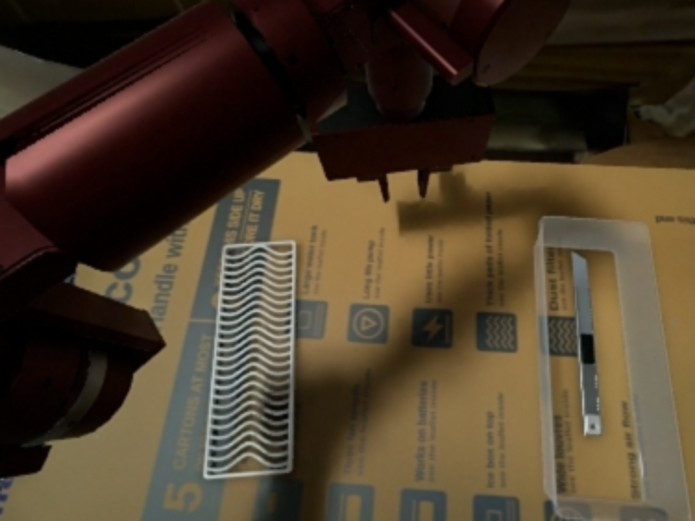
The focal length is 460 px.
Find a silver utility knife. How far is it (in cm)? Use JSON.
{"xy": [583, 307], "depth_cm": 52.0}
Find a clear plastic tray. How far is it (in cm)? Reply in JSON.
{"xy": [651, 363], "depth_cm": 46.0}
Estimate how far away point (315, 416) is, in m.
0.481
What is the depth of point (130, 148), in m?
0.153
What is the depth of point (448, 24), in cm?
18.8
